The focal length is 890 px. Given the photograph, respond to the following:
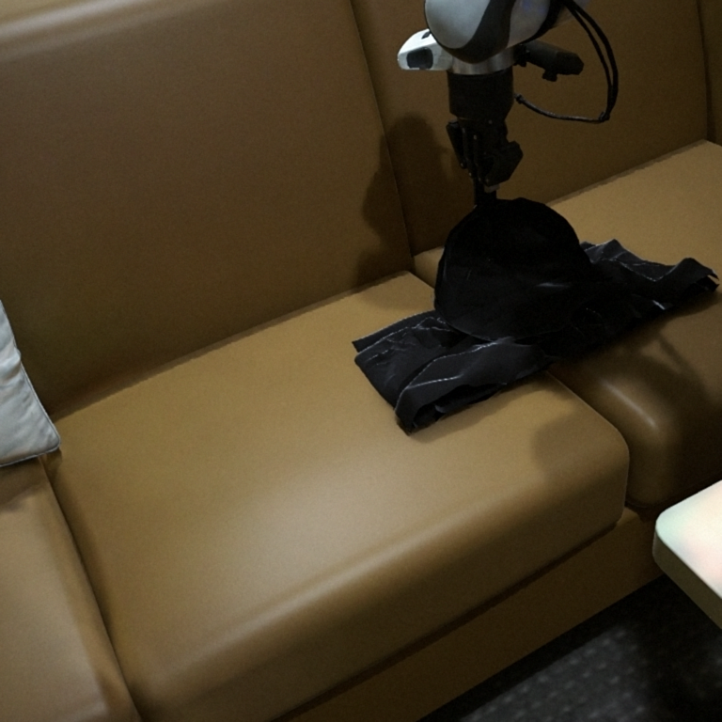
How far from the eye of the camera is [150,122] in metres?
1.11

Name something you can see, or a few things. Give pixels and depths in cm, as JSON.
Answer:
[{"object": "black garment", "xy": [523, 287], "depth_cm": 112.0}]

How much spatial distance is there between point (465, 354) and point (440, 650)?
13.39 inches

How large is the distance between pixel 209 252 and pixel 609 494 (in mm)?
590

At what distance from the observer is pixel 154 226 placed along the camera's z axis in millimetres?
1139

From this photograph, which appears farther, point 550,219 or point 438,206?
point 438,206

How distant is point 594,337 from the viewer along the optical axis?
1.08m

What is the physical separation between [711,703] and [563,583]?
318 millimetres

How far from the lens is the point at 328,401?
106.6 cm

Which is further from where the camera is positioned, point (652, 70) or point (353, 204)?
point (652, 70)

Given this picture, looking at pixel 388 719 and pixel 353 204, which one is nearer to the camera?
pixel 388 719

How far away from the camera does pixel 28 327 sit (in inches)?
43.94

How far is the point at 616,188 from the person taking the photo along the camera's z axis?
1407 millimetres

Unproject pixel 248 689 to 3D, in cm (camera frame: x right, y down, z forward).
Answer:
(-10.9, 31.8, 86.3)

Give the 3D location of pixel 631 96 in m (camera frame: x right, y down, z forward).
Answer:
(0.425, -0.416, 1.403)

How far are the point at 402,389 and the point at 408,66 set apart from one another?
36.4cm

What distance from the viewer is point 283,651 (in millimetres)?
857

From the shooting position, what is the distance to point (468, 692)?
1251 mm
